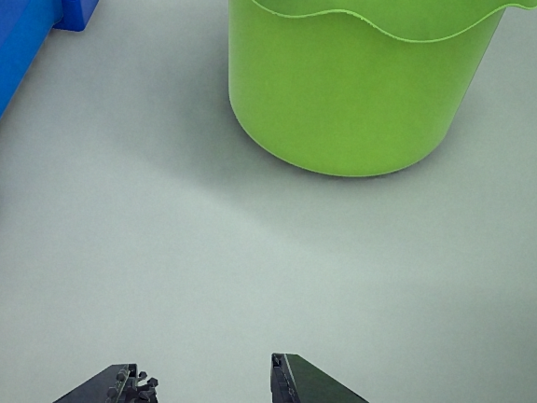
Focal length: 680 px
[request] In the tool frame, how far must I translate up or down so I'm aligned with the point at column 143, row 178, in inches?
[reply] down by 1.7 inches
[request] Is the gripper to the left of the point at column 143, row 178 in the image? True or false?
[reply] false
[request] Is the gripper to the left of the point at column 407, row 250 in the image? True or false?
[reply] true
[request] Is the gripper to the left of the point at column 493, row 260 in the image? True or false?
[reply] true
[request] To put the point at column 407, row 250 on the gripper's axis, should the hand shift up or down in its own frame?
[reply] down
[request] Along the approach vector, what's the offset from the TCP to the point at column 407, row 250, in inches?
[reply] 5.4 inches
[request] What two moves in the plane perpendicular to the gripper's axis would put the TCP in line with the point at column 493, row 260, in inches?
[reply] right by 4.0 inches, down by 2.4 inches
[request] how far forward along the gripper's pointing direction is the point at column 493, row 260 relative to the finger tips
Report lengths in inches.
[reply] 5.2 inches
